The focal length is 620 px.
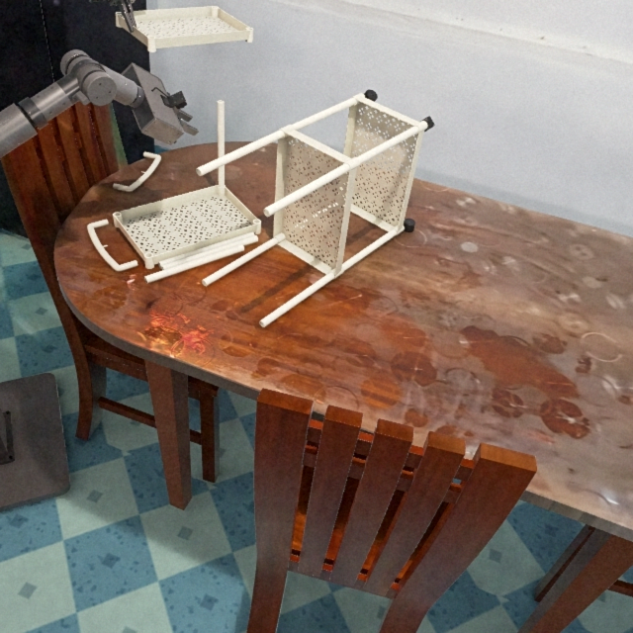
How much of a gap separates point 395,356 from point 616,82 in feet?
5.380

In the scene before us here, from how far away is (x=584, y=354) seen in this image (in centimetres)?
133.3

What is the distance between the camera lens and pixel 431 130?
8.573 ft

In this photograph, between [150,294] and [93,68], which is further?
[150,294]

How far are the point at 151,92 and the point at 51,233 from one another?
0.469m

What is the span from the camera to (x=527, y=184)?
2.612 metres

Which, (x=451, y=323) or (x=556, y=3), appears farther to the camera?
(x=556, y=3)

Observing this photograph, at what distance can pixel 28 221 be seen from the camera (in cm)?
144.3

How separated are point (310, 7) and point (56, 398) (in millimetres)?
1773

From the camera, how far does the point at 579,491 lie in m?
1.081

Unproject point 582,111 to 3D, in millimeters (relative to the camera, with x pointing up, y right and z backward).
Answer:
(780, 1009, -2356)

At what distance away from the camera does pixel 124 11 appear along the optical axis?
1524mm

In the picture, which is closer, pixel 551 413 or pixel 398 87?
pixel 551 413

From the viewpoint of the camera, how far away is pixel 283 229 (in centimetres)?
150.4

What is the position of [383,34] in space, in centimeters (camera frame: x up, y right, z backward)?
(111.1, 26.3, -243.9)

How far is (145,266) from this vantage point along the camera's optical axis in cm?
140.0

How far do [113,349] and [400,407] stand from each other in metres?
0.885
